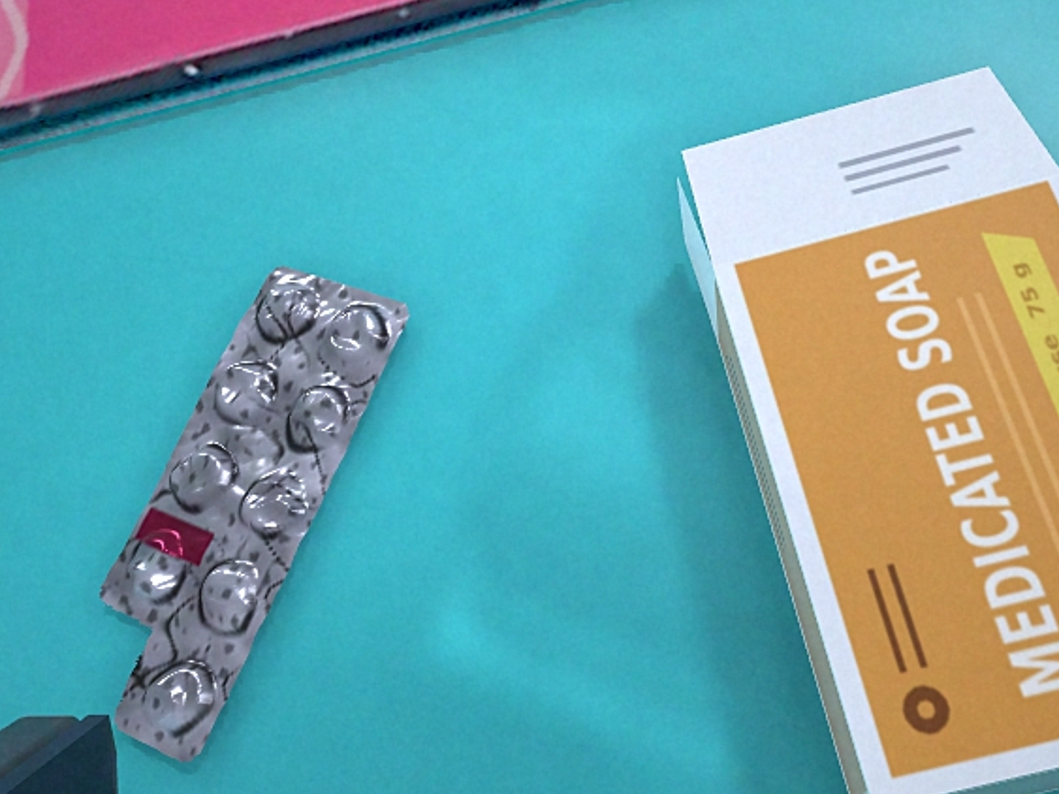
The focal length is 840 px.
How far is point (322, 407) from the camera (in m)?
0.171
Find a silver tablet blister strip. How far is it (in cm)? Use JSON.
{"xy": [226, 501], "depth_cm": 17.0}
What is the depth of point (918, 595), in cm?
11.9
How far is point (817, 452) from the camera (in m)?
0.127
